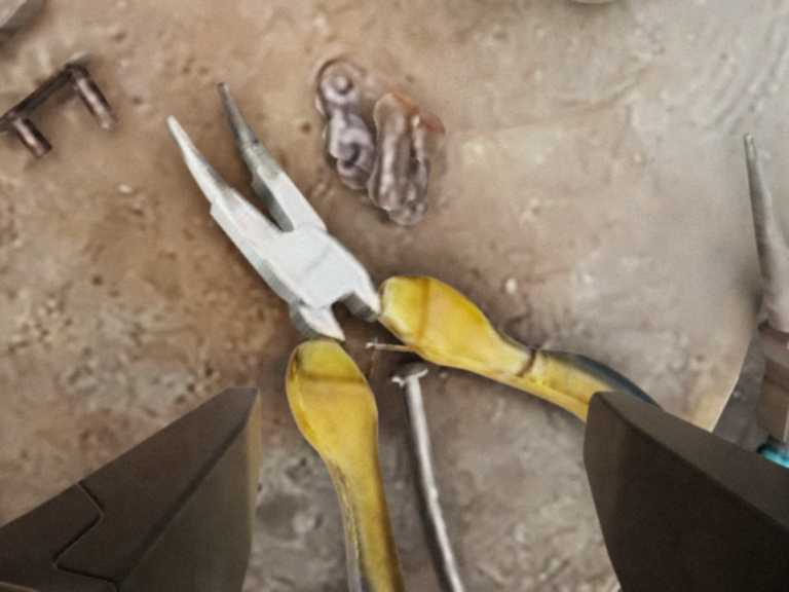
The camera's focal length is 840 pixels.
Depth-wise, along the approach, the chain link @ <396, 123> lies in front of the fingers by 5.5 cm.
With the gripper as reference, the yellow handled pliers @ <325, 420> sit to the left.
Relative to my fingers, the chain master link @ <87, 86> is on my left.
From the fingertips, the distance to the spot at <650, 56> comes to 9.5 cm.
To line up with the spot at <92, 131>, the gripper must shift left.
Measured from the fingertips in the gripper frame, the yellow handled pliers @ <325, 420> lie 1.4 cm left, 1.3 cm down and 2.7 cm forward.
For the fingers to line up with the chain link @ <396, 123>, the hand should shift 0.1 cm left.
